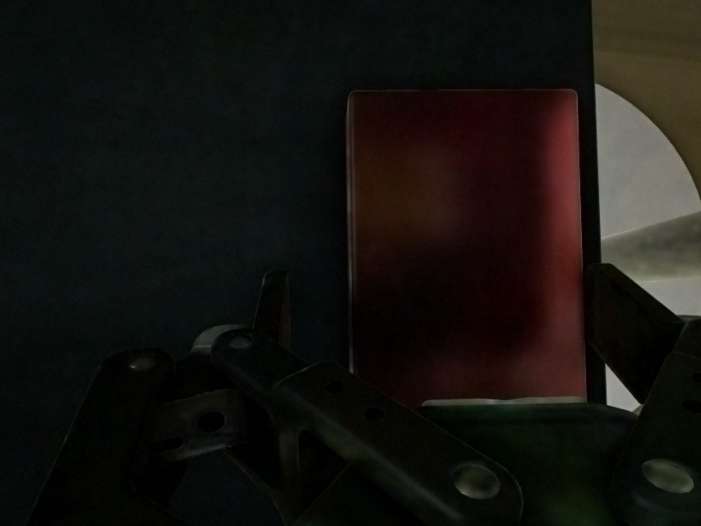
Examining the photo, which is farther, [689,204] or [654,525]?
[689,204]

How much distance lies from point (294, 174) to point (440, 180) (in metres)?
0.050

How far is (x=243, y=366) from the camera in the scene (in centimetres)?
10.3

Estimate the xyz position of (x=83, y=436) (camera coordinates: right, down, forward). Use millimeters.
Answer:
(-42, 27, 86)

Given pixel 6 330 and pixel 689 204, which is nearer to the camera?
pixel 6 330

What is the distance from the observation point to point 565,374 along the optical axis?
6.16 inches

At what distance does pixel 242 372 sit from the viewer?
0.102m

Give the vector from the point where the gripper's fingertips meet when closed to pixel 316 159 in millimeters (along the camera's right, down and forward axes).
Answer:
(-35, -39, 10)

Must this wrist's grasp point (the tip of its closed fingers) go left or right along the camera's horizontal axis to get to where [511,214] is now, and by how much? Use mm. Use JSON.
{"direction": "right", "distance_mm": 21}

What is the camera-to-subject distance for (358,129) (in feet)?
0.512

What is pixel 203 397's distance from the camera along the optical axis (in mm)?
106

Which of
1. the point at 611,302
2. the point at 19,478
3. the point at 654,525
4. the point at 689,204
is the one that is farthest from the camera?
the point at 689,204

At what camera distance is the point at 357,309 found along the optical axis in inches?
6.08

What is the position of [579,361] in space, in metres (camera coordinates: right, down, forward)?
(0.064, 0.028, 0.157)

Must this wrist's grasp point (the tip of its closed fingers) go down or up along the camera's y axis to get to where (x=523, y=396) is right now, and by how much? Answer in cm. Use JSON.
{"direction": "down", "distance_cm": 3.3}

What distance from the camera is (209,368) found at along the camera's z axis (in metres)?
0.112

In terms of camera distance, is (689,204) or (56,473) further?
(689,204)

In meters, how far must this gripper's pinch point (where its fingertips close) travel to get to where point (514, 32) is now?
0.089

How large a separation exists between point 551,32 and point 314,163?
0.298 ft

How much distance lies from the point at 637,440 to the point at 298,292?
0.383 feet

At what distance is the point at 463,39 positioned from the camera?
0.185m

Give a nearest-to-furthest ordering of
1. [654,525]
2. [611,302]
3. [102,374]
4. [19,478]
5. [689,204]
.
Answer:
1. [654,525]
2. [102,374]
3. [611,302]
4. [19,478]
5. [689,204]

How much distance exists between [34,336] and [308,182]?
101 mm

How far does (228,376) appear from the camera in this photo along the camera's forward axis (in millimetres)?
106

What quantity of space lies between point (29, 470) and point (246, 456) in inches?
4.10

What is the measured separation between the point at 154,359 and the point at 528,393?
0.337ft

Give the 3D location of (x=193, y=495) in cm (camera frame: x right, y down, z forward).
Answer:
(-5.0, 7.4, 17.5)
